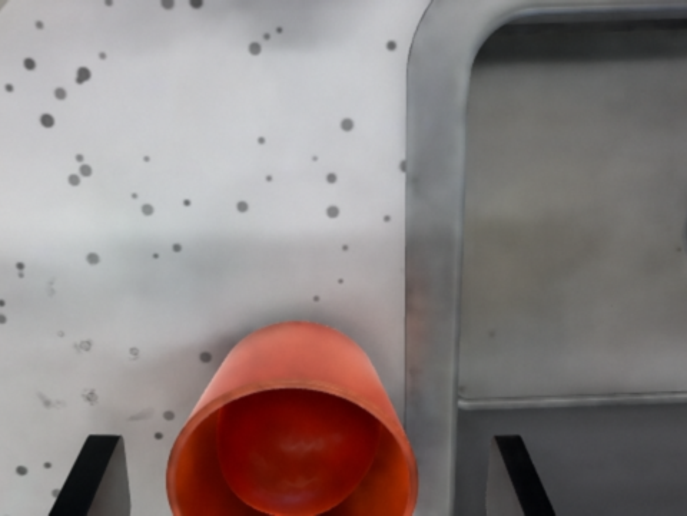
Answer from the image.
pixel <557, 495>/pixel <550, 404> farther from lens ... Pixel <550, 404>.
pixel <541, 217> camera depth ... 0.256 m.
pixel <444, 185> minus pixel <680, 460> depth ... -0.077 m.
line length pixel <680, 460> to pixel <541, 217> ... 0.098 m.
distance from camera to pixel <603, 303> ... 0.269 m.
